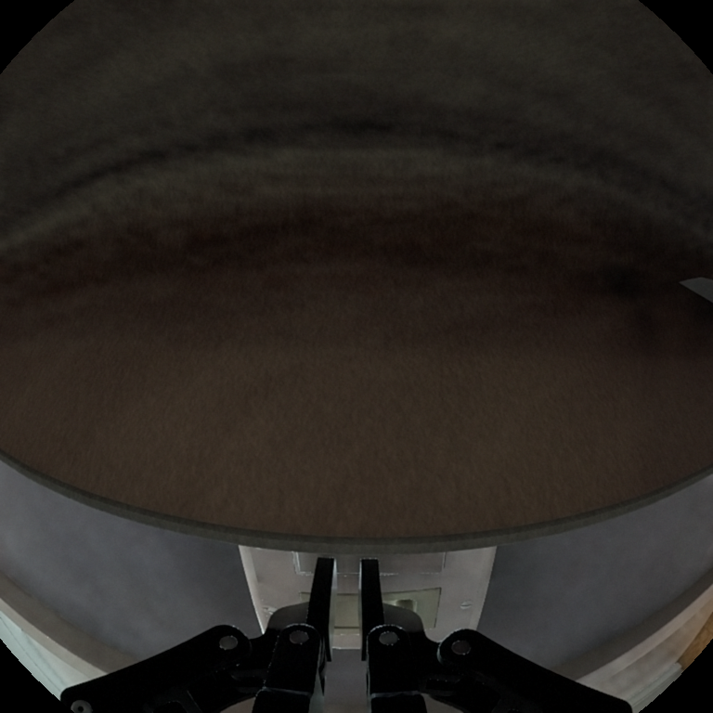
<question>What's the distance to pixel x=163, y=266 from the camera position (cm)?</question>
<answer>11.2</answer>
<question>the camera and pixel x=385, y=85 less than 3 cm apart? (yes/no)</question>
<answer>No.</answer>
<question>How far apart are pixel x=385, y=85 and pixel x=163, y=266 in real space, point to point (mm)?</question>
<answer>110</answer>
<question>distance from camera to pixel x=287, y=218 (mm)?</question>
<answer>113</answer>
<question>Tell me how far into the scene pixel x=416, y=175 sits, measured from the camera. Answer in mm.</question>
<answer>107</answer>
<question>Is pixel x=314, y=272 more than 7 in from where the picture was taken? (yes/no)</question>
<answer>No.</answer>
